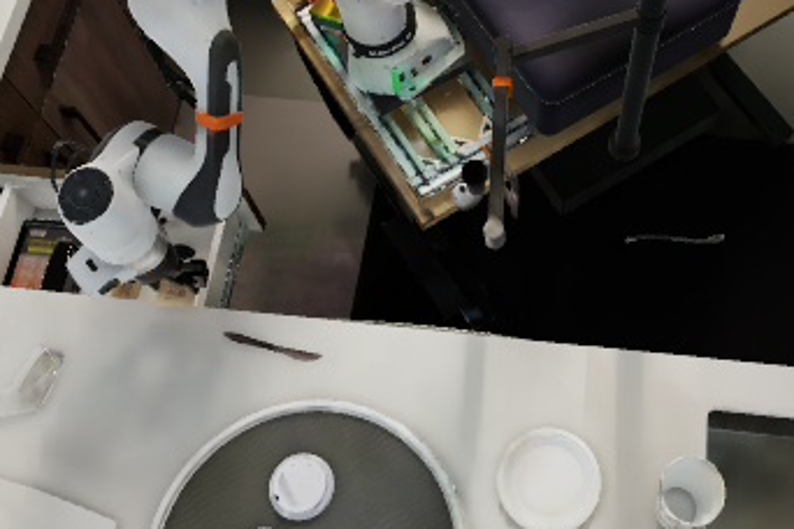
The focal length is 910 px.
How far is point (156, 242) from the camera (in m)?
1.217
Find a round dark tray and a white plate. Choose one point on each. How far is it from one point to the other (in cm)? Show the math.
Round dark tray: pixel (381, 516), depth ≈ 130.4 cm
White plate: pixel (542, 472), depth ≈ 135.1 cm
Offset across the image ≈ 23.6 cm
Depth offset = 135.1 − 130.4 = 4.7 cm
Distance = √(offset across the image² + depth offset²) = √(23.6² + 4.7²) = 24.1 cm
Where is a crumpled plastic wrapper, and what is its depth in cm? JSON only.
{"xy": [31, 393], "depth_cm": 138.7}
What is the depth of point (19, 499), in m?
1.327
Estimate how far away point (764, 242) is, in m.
2.436
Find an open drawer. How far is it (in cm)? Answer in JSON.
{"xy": [33, 198], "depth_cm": 165.7}
